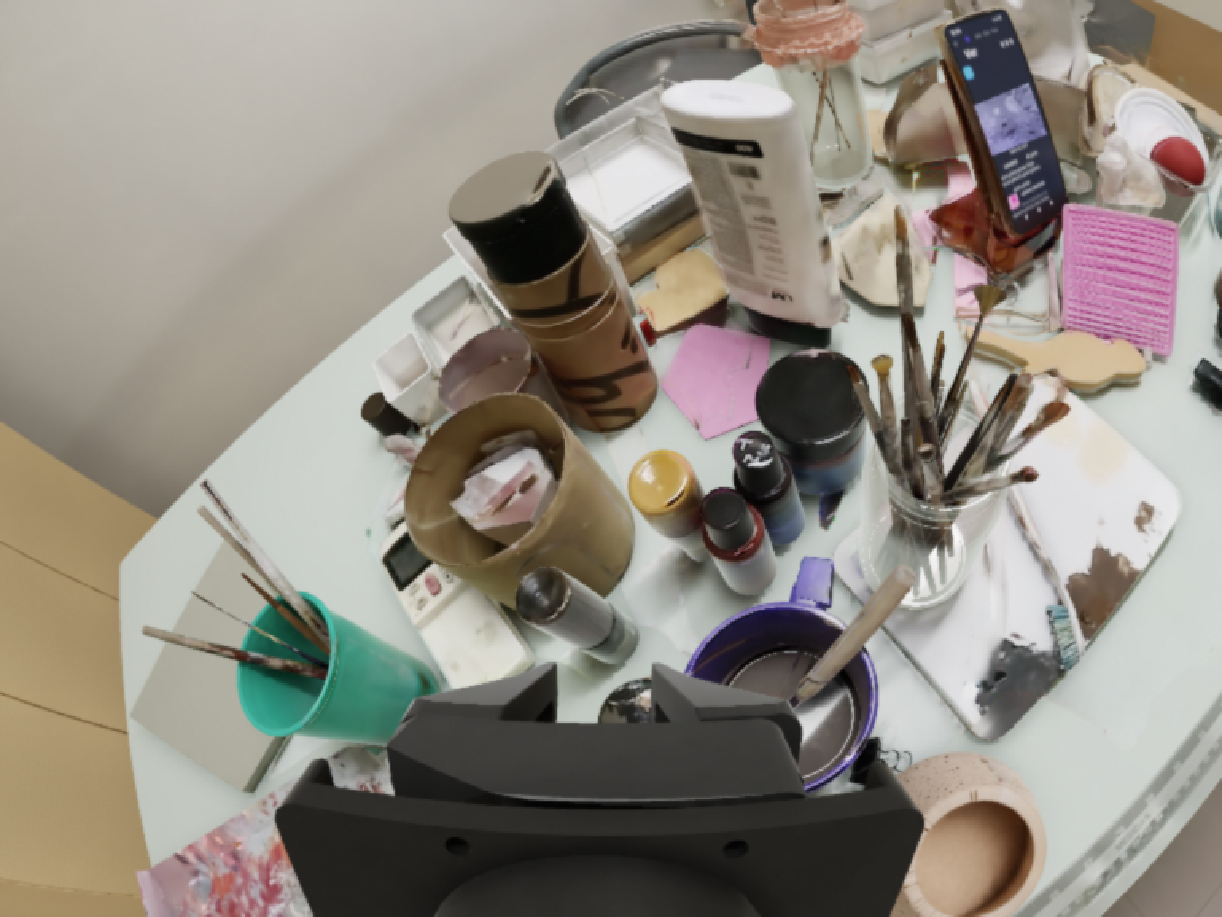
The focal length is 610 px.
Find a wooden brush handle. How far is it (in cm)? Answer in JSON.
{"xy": [877, 613], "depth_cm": 21.0}
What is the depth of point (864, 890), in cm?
7.6
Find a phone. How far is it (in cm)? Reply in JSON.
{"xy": [995, 72], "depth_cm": 29.7}
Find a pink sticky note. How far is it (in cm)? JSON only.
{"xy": [719, 386], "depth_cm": 43.2}
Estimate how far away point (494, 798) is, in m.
0.088
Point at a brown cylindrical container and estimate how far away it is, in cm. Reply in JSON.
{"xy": [602, 551], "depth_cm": 35.9}
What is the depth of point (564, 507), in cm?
31.7
